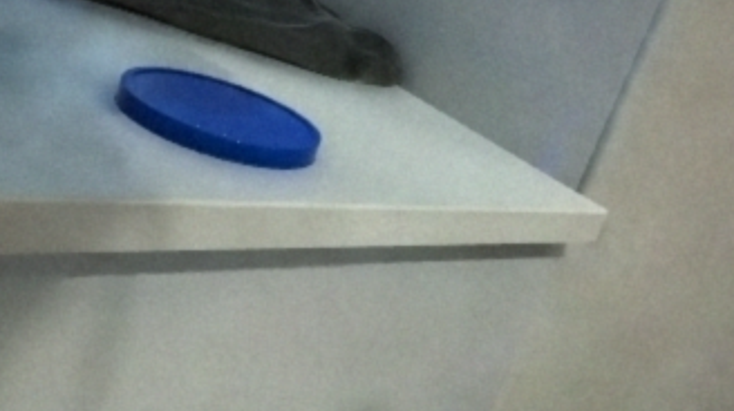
**How far apart, point to point, are the blue lid seen at (233, 112) and the spot at pixel (191, 110)?**
0.8 inches

**More than 12 inches between the camera and the blue lid seen at (233, 112)? Write 1 for yes and 0 for no.**
1

**Find the distance between the spot at pixel (605, 389) and the camera.**
24.3 inches

